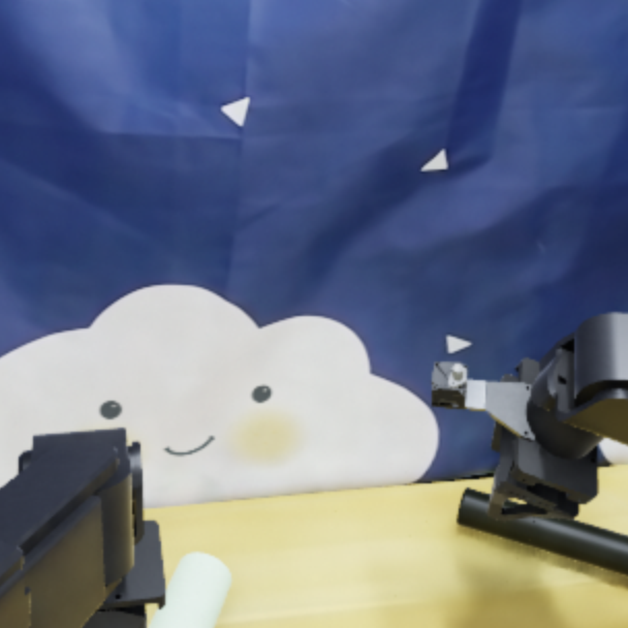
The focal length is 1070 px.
### Find the distance between the black microphone at (593,546) and the camera. Use cm.
98 centimetres

### How far away from the viewer does pixel (294,480) sit? Use cm.
104 centimetres

### how far past pixel (426,110) is pixel (234,472), depth-wise
Use cm.
21 centimetres

### How long would a straight line from pixel (525,60) to the black microphone at (593,546) be? Use cm.
44 centimetres

